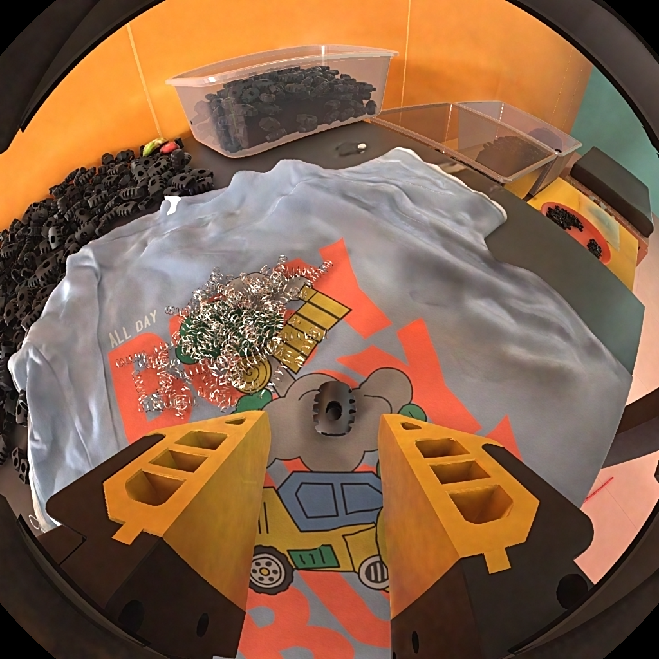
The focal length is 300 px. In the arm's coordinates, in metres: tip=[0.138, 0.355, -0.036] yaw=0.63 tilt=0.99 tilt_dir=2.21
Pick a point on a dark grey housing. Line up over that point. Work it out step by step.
Dark grey housing: pixel (327, 398)
Spot straight below the gripper: (325, 437)
Error right in the picture ≈ 0.001 m
Error up in the picture ≈ 0.013 m
Picture right, in the arm's axes = (cos(yaw), sin(yaw)) = (cos(0.63), sin(0.63)) = (0.808, 0.589)
Picture up, in the arm's axes = (-sin(yaw), cos(yaw)) = (-0.589, 0.808)
Move = error right × picture right + error up × picture up = 0.001 × (0.808, 0.589) + 0.013 × (-0.589, 0.808) = (-0.007, 0.011) m
New position = tip + move = (0.138, 0.355) + (-0.007, 0.011) = (0.131, 0.366) m
Distance to move = √((-0.007)² + 0.011²) = 0.013 m
Lined up already (within 0.02 m)? 0.013 < 0.02, so yes
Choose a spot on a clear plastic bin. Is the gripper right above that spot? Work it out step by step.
Clear plastic bin: pixel (222, 102)
Spot straight below the gripper: (325, 437)
Error right in the picture ≈ -0.086 m
Error up in the picture ≈ 0.228 m
Picture right, in the arm's axes = (cos(yaw), sin(yaw)) = (cos(0.63), sin(0.63)) = (0.808, 0.589)
Picture up, in the arm's axes = (-sin(yaw), cos(yaw)) = (-0.589, 0.808)
Move = error right × picture right + error up × picture up = -0.086 × (0.808, 0.589) + 0.228 × (-0.589, 0.808) = (-0.204, 0.134) m
New position = tip + move = (0.138, 0.355) + (-0.204, 0.134) = (-0.066, 0.489) m
Distance to move = √((-0.204)² + 0.134²) = 0.244 m
Lined up (within 0.02 m)? 0.244 ≥ 0.02, so no
